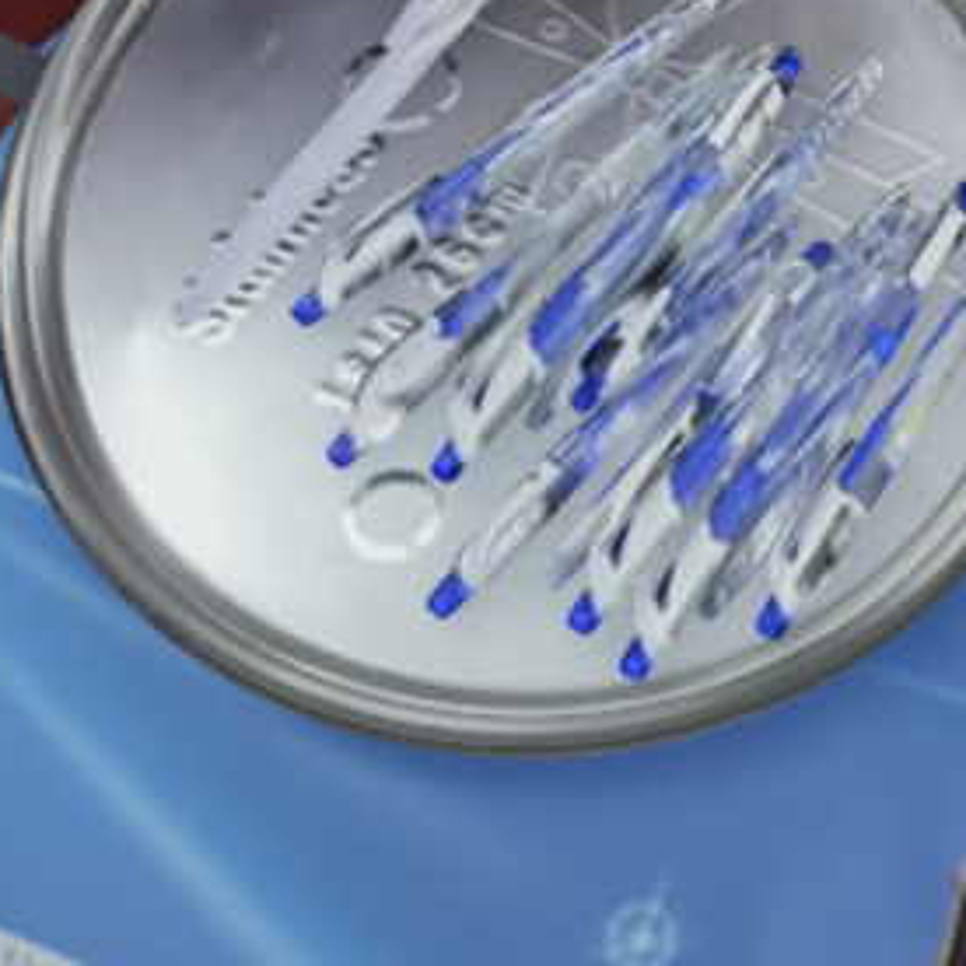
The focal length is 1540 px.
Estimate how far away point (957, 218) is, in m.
0.36
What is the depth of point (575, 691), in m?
0.33
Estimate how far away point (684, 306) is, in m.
0.36
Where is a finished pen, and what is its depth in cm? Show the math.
Position in the image: (712, 313)
Endpoints: (434, 613), (797, 209)
Apparent size = √((797 - 434)² + (613 - 209)²) = 543 px
Actual size ≈ 12.7 cm
Distance from the camera = focal length × actual size / apparent size = 1540 × 12.7 / 543 = 36.0 cm
